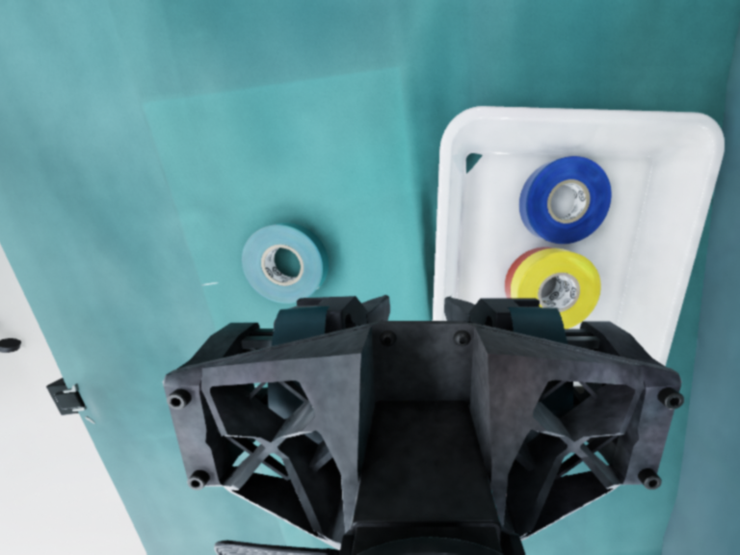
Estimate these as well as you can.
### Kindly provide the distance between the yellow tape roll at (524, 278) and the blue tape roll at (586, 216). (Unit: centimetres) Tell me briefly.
roughly 8.1 cm

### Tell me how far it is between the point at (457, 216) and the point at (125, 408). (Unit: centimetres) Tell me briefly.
They're about 44.4 cm apart.

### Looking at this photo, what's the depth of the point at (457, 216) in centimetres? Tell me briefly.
Approximately 25.8 cm.

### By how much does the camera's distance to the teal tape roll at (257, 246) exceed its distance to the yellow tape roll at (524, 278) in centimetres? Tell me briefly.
by 4.0 cm

